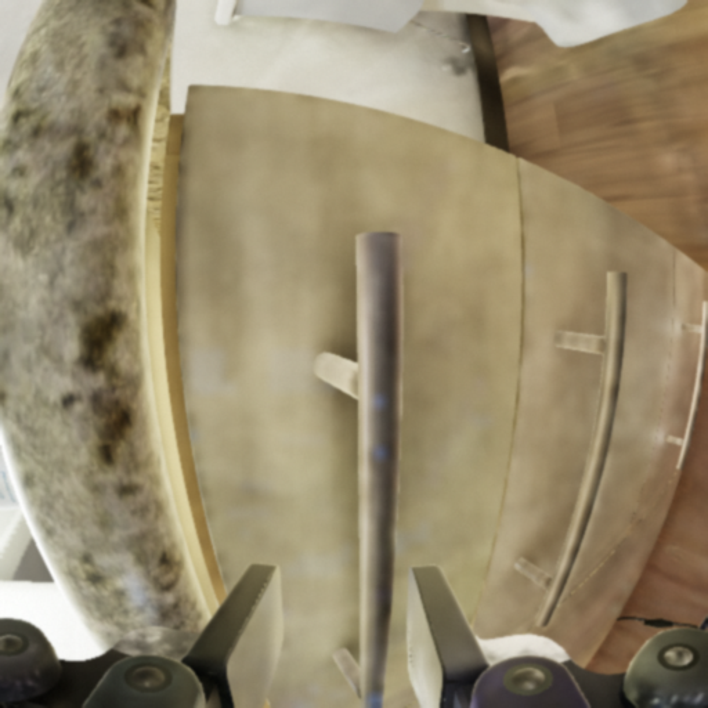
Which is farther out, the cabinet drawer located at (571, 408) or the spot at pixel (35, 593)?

the spot at pixel (35, 593)

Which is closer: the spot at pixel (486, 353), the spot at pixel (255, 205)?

the spot at pixel (255, 205)

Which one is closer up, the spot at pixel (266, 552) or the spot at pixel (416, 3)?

the spot at pixel (266, 552)

